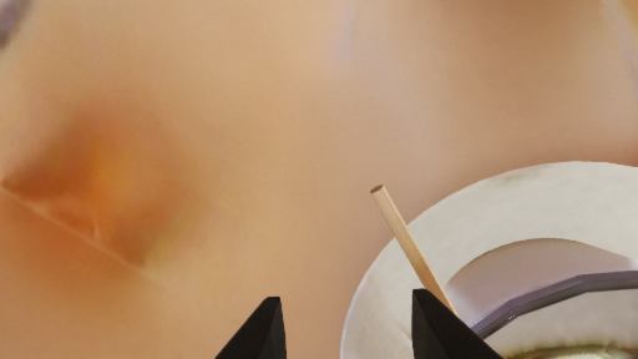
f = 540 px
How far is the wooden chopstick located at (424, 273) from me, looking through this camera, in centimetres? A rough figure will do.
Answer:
Estimated at 15 cm.
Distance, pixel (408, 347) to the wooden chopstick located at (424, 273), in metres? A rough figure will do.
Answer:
Close to 0.11 m.
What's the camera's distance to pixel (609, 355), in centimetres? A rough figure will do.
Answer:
Maybe 24 cm.
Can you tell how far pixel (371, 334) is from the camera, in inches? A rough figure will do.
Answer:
It's about 9 in away.
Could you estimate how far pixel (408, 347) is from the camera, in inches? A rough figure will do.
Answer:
The depth is 10 in.
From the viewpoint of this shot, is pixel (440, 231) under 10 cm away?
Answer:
no
